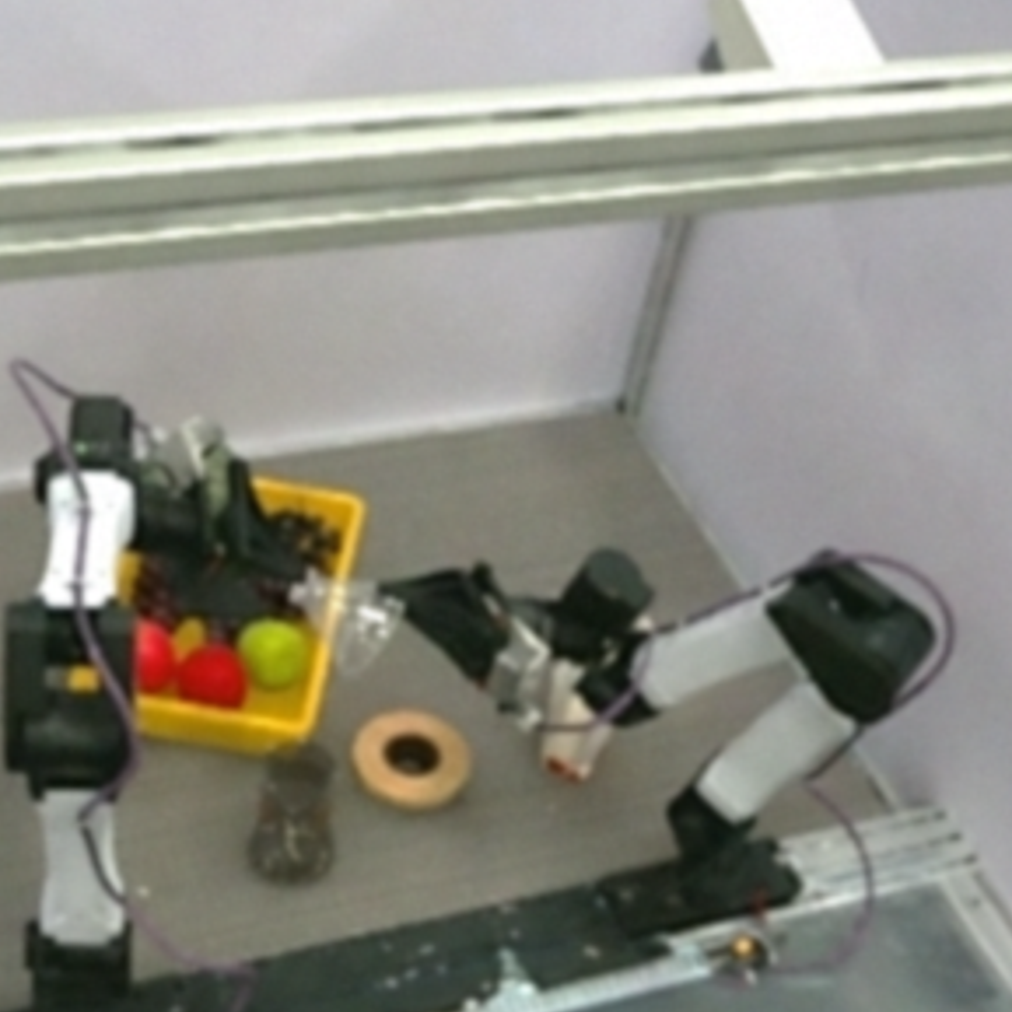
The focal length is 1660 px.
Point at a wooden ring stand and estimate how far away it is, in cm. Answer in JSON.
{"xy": [439, 761], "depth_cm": 169.6}
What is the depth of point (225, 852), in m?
1.62
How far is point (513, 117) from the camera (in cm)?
63.9
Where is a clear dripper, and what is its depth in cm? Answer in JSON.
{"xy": [337, 611], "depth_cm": 149.1}
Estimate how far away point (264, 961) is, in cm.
154.1
